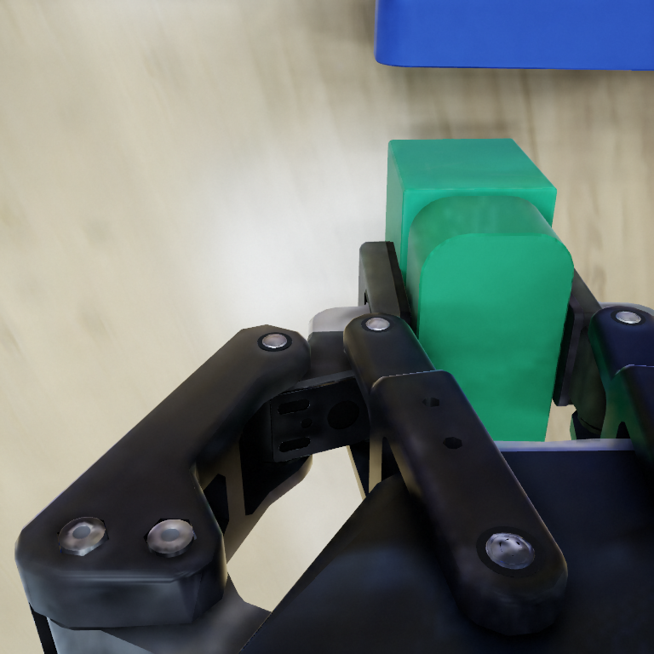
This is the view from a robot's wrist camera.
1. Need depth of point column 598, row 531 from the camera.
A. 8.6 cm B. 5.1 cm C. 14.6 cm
A
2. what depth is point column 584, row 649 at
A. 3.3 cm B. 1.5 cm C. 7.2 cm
C
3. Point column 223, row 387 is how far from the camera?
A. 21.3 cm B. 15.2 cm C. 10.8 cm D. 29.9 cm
C
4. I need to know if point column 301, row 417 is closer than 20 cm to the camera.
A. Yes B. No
A
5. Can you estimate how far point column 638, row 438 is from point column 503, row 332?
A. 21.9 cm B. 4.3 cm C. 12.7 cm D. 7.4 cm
B
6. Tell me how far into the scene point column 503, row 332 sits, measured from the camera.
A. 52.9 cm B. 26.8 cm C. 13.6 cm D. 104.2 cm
C
